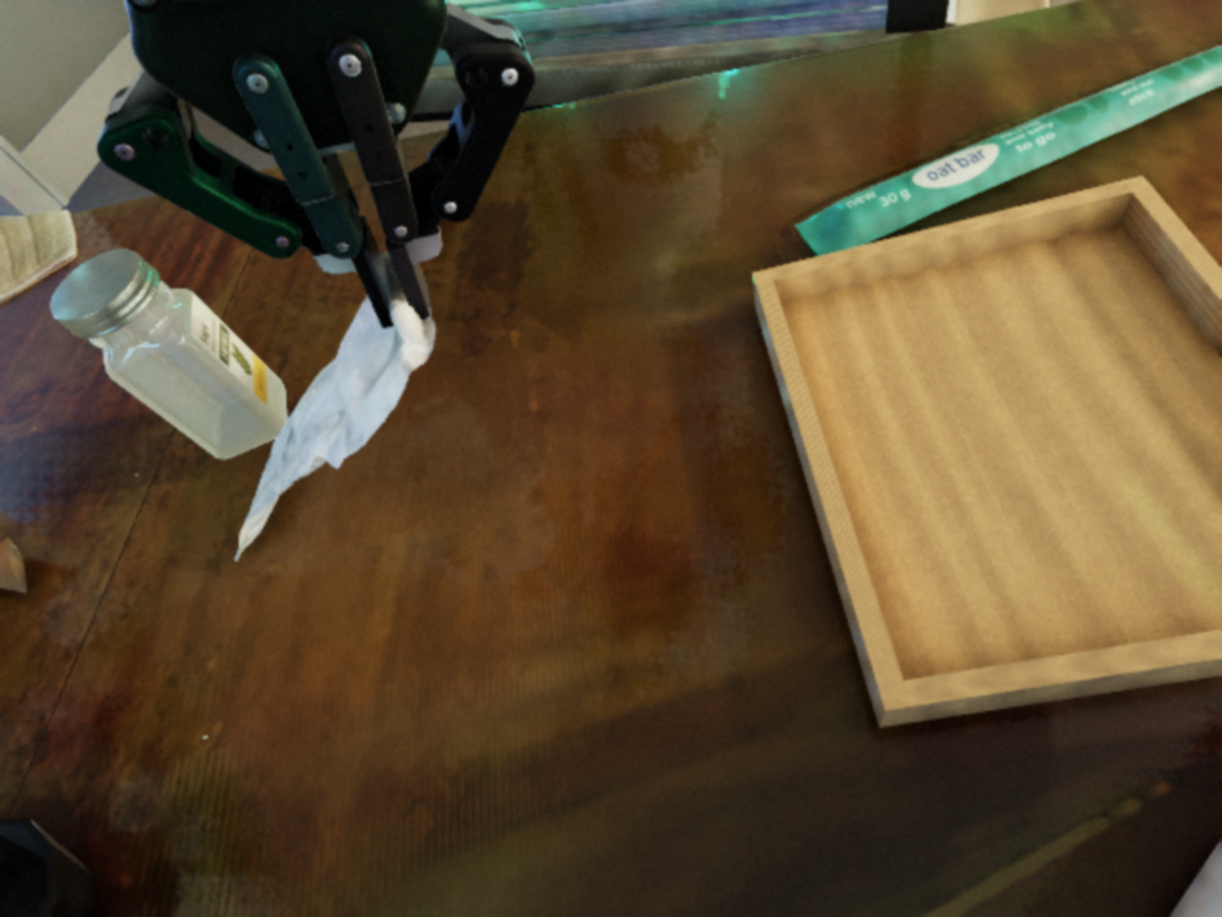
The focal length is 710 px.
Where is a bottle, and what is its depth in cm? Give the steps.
Position in the image: (197, 348)
Edges: (135, 318), (262, 445)
Span in pixels = √((262 - 135)² + (445 - 318)²) = 180 px
True span ≈ 9.0 cm
Distance from the camera = focal length · true span / span in pixels = 710 · 9.0 / 180 = 35.5 cm
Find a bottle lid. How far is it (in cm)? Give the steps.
Position in the image: (86, 291)
Edges: (68, 329), (141, 257)
Span in pixels = √((141 - 68)² + (329 - 257)²) = 103 px
True span ≈ 4.2 cm
Distance from the camera = focal length · true span / span in pixels = 710 · 4.2 / 103 = 29.0 cm
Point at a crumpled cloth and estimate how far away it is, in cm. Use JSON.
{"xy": [363, 383], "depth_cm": 29.1}
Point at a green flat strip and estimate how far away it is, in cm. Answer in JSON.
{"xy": [846, 230], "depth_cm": 35.4}
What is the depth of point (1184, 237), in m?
0.285
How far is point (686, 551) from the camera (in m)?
0.292
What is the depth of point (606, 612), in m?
0.286
